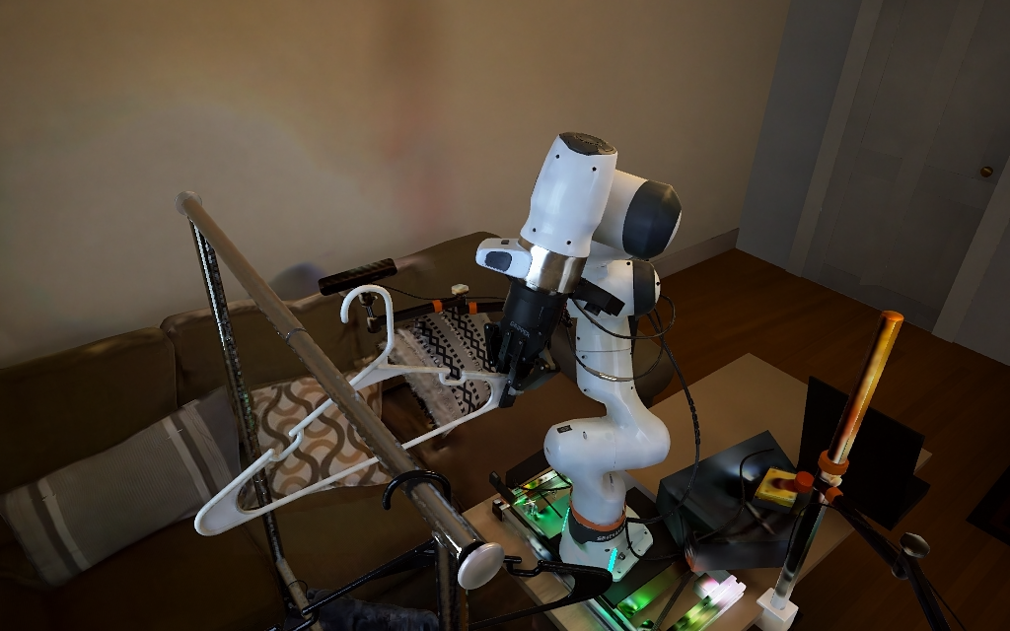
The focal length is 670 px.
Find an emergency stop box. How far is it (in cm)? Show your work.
Location: (775, 497)
Edges: (777, 511), (787, 471)
Size in the image = sqrt((787 - 777)^2 + (511 - 471)^2) = 41 px
Real size ≈ 10.0 cm
Distance from the camera = focal length * real size / size in the image = 670 * 10.0 / 41 = 163.4 cm
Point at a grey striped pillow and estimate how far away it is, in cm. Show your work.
Location: (129, 494)
Edges: (111, 446), (153, 533)
Size in the image = sqrt((153 - 111)^2 + (533 - 446)^2) = 97 px
Real size ≈ 27.7 cm
Distance from the camera = focal length * real size / size in the image = 670 * 27.7 / 97 = 191.3 cm
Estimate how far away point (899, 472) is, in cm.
154.3
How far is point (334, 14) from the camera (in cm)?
228.3
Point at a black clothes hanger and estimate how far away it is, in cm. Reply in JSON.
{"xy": [597, 585], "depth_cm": 69.2}
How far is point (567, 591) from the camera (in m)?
1.499
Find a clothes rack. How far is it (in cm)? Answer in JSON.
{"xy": [325, 372], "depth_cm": 64.3}
